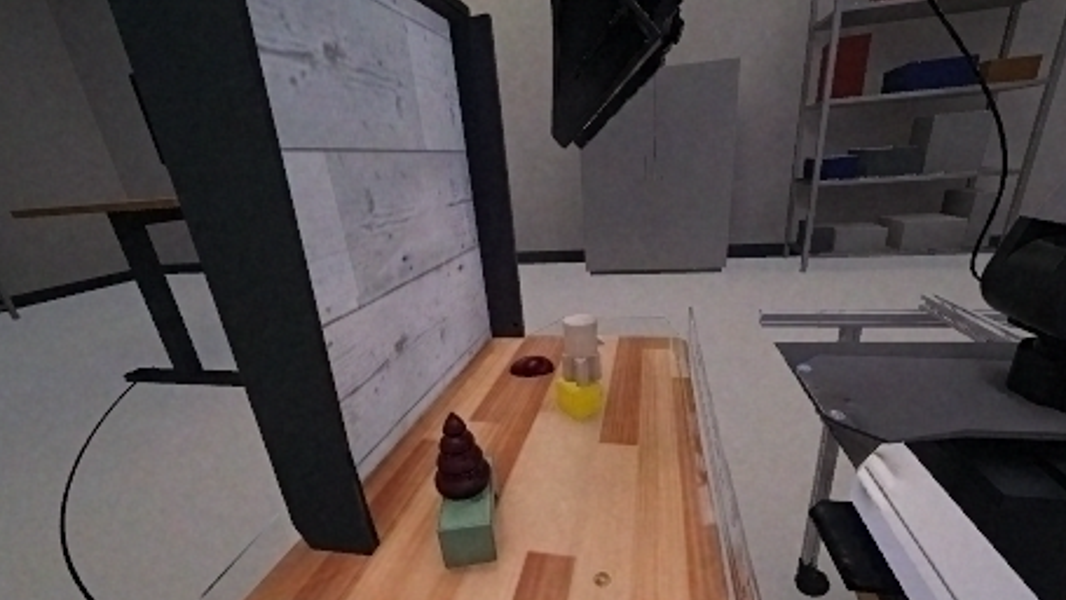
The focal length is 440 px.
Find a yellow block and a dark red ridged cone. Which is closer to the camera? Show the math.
Yellow block: at (591, 404), depth ≈ 38.0 cm
Dark red ridged cone: at (453, 481), depth ≈ 25.1 cm
Comparison: 25.1 < 38.0
Closer: dark red ridged cone
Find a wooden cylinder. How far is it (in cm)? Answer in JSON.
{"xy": [582, 348], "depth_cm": 36.2}
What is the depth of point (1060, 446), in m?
0.296
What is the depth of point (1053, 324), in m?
0.269
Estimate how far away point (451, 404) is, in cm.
42.0
